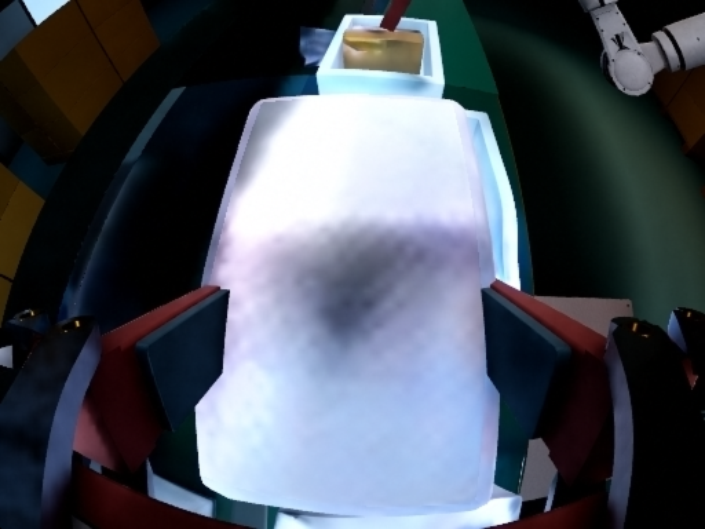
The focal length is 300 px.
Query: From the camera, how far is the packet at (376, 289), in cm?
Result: 7.6
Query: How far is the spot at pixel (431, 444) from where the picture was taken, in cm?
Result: 6.2
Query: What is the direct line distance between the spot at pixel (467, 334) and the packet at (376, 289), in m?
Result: 0.026
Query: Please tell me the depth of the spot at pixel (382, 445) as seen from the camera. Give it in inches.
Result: 2.5
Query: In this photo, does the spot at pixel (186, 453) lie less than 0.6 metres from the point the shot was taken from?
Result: yep
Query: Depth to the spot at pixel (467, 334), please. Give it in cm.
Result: 7.1
